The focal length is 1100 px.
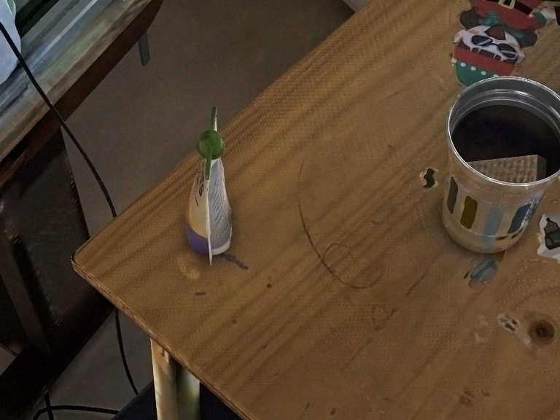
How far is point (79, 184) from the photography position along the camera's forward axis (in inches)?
79.56

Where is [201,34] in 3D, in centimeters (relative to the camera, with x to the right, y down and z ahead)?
(-15.8, -35.3, 221.2)

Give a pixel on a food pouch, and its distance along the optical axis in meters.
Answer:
[211, 226], 0.826 meters

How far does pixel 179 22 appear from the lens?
2.227 metres

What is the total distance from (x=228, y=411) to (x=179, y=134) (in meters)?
0.822

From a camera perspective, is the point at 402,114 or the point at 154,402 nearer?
the point at 402,114

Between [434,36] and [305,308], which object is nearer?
[305,308]

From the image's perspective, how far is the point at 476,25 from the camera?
1.010 m

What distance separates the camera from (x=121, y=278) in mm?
866

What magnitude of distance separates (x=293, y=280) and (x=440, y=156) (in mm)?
174

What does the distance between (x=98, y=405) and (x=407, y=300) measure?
1048 millimetres

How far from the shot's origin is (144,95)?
6.985 feet

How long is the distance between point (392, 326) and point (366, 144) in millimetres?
172

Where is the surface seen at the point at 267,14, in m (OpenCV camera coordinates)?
(-0.026, -0.398, 2.242)

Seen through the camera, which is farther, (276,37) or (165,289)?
(276,37)

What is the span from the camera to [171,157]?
2055 millimetres

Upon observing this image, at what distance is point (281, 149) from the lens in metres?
0.934

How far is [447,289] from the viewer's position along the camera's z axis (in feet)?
2.840
